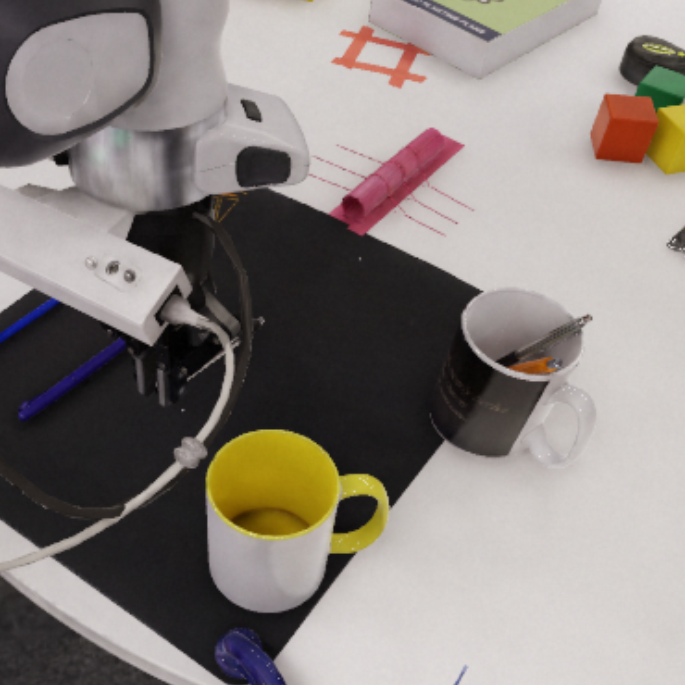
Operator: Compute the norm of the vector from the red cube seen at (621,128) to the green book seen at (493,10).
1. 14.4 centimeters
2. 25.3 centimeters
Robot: 2
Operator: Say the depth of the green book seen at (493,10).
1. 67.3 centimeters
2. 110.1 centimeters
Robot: 2
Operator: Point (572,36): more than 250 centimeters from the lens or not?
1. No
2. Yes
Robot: 1
